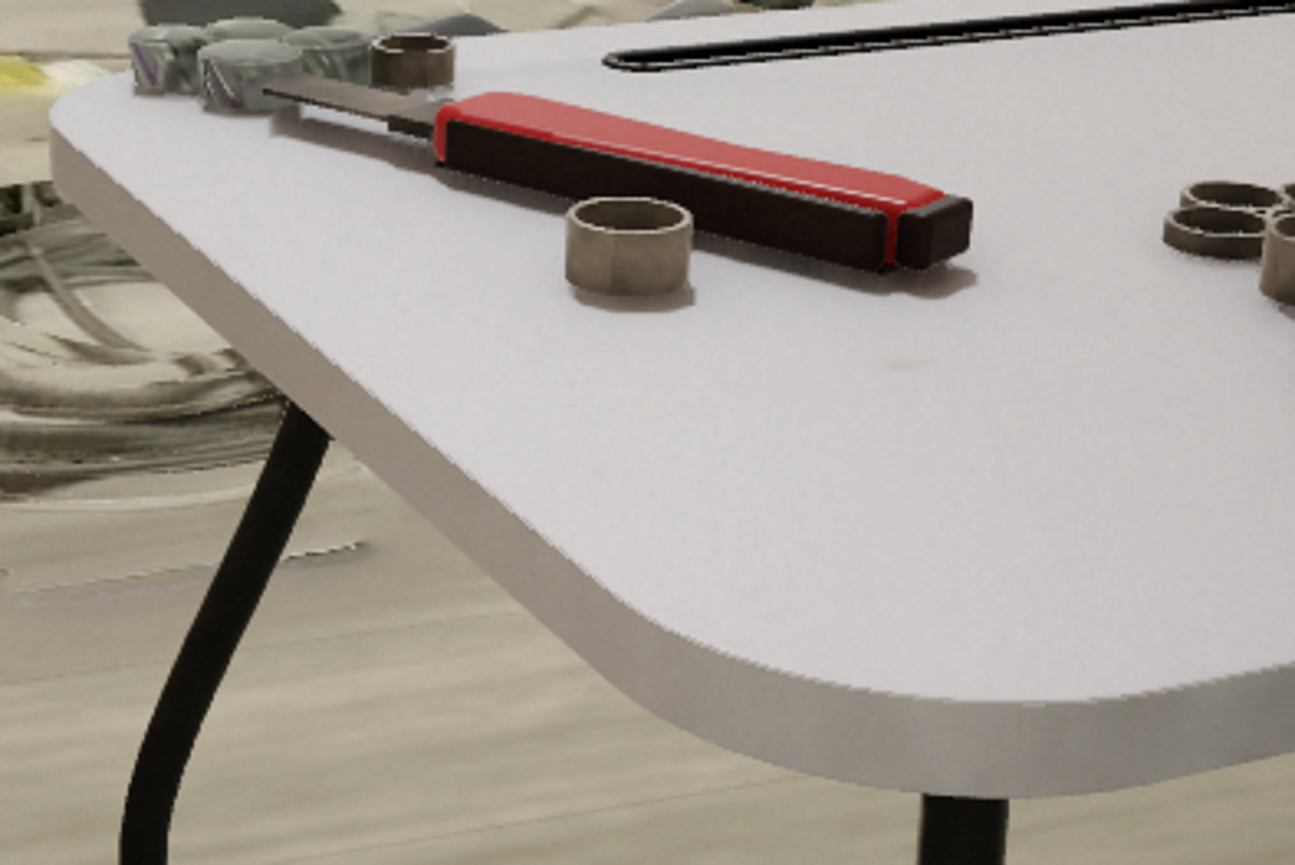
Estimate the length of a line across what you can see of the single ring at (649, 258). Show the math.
Physical size ≈ 2.5 cm
Edges: (566, 246), (690, 246)
Size in pixels = 690 - 566 = 124 px
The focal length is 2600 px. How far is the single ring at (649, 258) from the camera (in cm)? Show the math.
Depth = focal length · physical size / size in pixels = 2600 · 2.5 / 124 = 52.4 cm
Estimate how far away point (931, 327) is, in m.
0.510
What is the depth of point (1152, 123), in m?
0.651
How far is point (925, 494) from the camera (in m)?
0.434
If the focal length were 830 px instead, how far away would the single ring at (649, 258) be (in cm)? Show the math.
Depth = focal length · physical size / size in pixels = 830 · 2.5 / 124 = 16.7 cm
